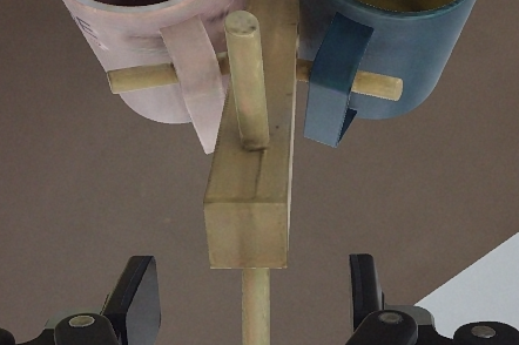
**How far off is the wooden mug rack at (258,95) from the hand's fingertips? A rough figure will do.**
About 2 inches.

**Please give the horizontal and the vertical move that line up the jaws with the point at (489,40). A rough figure will do.**
Right by 6 inches, then up by 1 inch.

**I'm aiming for the point at (62,67): left or right from here?**
Left.

**Tell me how much farther the gripper must advance to line up with the point at (62,67). A rough figure will do.**
About 14 inches.

**Would a 9 inches advance of the TCP along its approach vector fall short of the point at (489,40)? (yes/no)**
Yes.

